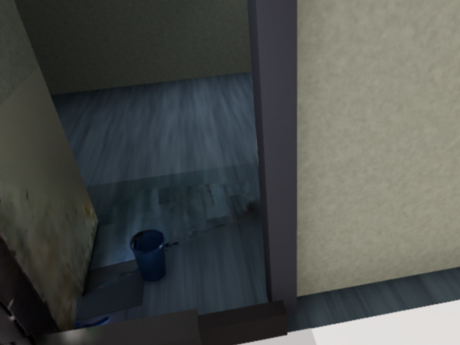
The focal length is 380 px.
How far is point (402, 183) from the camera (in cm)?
142.1
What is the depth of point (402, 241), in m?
1.599
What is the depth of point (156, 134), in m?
3.093
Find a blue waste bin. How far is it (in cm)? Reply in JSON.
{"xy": [148, 252], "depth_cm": 166.4}
